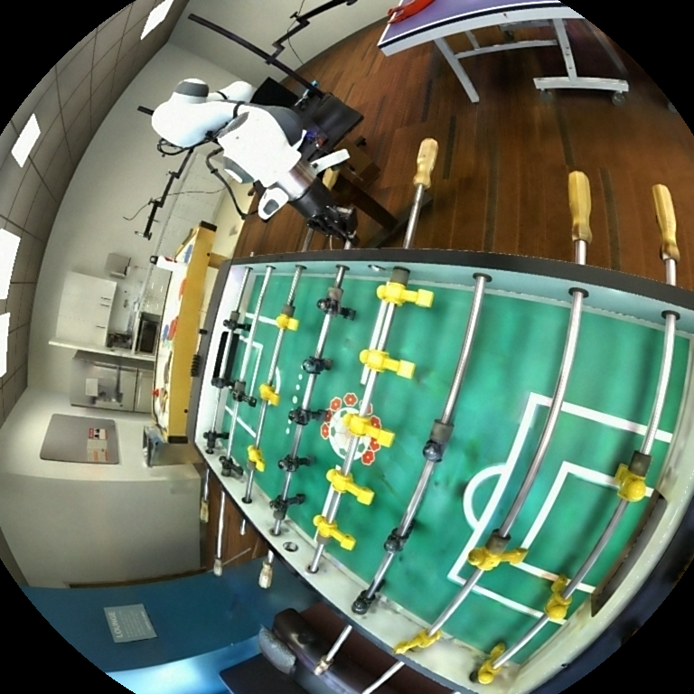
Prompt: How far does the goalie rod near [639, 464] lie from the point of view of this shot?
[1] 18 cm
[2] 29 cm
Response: 1

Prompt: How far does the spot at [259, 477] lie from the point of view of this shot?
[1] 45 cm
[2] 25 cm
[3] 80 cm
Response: 3

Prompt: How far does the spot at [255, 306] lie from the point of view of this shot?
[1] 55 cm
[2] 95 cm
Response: 2

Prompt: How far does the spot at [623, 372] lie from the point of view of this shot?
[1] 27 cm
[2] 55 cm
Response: 1

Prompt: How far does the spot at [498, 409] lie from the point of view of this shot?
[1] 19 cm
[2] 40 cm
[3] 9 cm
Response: 2

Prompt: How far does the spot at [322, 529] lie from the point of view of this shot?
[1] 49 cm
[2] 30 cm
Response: 1

